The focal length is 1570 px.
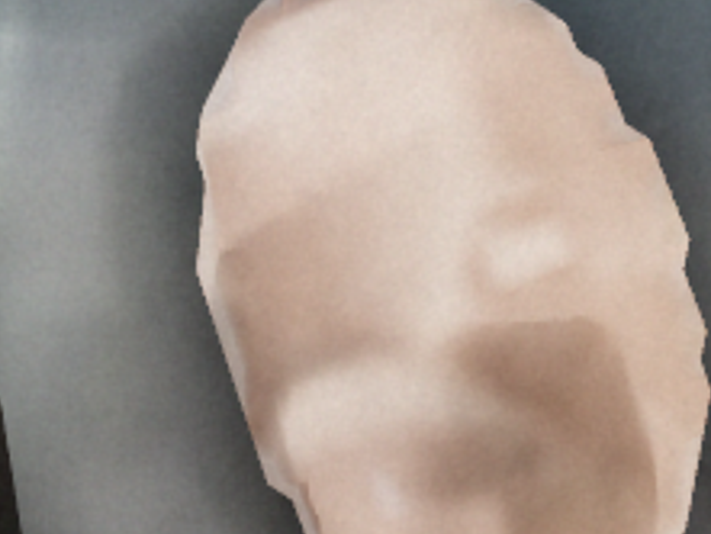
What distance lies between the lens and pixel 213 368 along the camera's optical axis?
0.122 metres

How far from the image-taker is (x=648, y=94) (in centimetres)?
12.4

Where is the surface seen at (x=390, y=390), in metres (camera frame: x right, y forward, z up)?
(0.002, 0.102, -0.008)

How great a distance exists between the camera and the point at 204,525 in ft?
0.391

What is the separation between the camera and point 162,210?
4.91 inches

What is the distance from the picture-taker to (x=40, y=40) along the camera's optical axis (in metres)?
0.129

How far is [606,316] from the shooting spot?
10.5 centimetres

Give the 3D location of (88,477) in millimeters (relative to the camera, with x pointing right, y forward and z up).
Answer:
(-20, 120, -15)

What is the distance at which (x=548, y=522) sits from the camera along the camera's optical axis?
0.333 feet

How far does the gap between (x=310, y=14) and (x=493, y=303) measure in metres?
0.025

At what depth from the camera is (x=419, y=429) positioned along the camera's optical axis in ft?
0.333

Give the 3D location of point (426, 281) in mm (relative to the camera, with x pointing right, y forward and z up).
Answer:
(5, 103, -1)

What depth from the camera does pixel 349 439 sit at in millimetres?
103

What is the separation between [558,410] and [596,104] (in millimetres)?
24
